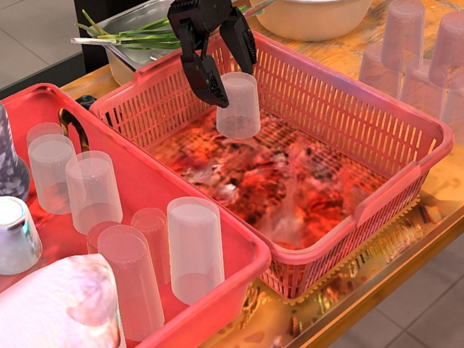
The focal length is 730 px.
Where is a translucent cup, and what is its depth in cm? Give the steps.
Location: (191, 262)
Opposite edges: (169, 252), (222, 248)
Span in pixels = √((222 - 169)² + (252 - 248)²) = 53 px
Real span ≈ 6.0 cm
Distance from the camera = focal length × real span / span in pixels = 730 × 6.0 / 53 = 82.6 cm
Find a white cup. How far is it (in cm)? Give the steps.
Location: (8, 236)
Opposite edges: (5, 196), (15, 274)
Span in pixels = √((15 - 5)² + (274 - 196)²) = 79 px
Real span ≈ 9.6 cm
Distance from the camera = focal length × real span / span in pixels = 730 × 9.6 / 79 = 88.7 cm
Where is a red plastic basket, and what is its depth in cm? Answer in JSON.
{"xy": [307, 205], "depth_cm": 95.8}
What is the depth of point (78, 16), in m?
1.677
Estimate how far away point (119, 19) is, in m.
1.198
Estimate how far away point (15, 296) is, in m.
0.693
